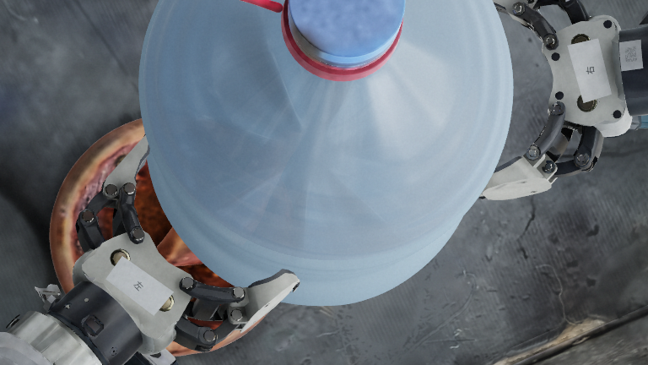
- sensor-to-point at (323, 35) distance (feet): 3.9
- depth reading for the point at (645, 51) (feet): 4.6
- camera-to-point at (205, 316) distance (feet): 4.7
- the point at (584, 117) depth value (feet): 4.6
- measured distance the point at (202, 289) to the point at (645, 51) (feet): 1.1
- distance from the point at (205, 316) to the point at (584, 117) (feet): 0.9
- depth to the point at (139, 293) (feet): 4.5
